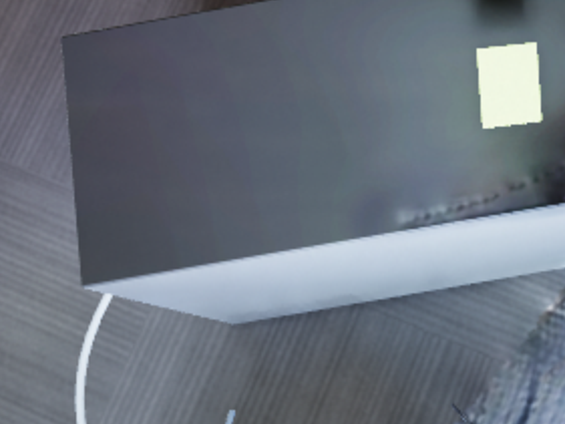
Operator: Depth-wise, how much farther is the spot at pixel (x=31, y=133) than the spot at pixel (x=222, y=201)?
Robot: ~1.9 ft.
Operator: Seen from the camera, which is farther off, the spot at pixel (x=553, y=97) or the spot at pixel (x=208, y=390)?
Robot: The spot at pixel (x=208, y=390).
Operator: Which sits closer to the camera, the spot at pixel (x=385, y=141) or the spot at pixel (x=9, y=159), in this frame?
Robot: The spot at pixel (x=385, y=141).
Operator: is the camera less than 2 ft away from the spot at pixel (x=194, y=348)
Yes or no?
Robot: No.
Operator: Give the 3D distance separating the spot at pixel (x=194, y=348) and the spot at pixel (x=31, y=133).
Robot: ~1.3 ft.
